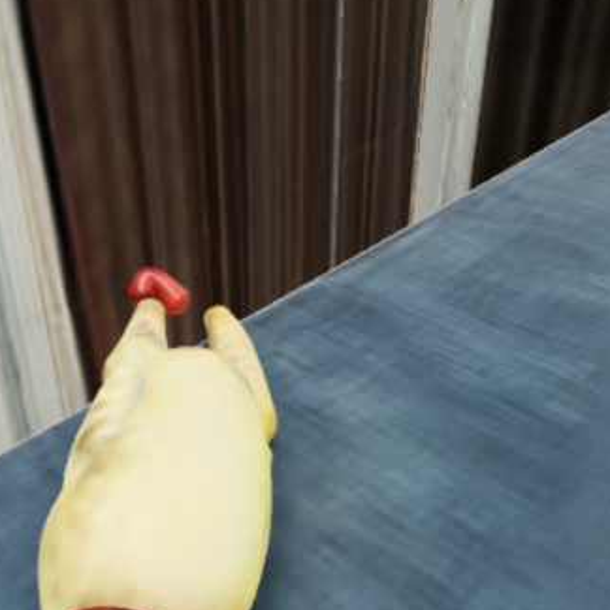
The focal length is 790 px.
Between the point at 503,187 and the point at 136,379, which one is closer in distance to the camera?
the point at 136,379

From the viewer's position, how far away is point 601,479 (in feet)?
0.520

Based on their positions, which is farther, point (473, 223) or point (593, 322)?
point (473, 223)

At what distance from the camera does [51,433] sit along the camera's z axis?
0.164 m

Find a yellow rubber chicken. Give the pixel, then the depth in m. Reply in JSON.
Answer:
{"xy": [170, 561], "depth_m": 0.106}

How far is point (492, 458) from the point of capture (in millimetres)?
162

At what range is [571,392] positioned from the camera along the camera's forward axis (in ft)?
0.592

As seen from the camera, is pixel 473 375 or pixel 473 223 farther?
pixel 473 223

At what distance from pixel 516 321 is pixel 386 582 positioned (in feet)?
0.289

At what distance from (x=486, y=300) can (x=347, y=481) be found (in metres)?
0.076

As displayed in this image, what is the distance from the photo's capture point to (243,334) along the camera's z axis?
6.99 inches

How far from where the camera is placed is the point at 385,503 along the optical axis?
15.1 cm

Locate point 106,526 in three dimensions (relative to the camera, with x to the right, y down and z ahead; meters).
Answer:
(-0.028, 0.031, 0.108)

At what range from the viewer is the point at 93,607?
10.4 cm

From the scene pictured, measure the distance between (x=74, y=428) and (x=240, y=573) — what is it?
67 millimetres

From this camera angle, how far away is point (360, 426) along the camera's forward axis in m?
0.169

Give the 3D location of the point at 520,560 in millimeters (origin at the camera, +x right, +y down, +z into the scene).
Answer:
(36, 43, 142)

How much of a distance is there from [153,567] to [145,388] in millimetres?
40
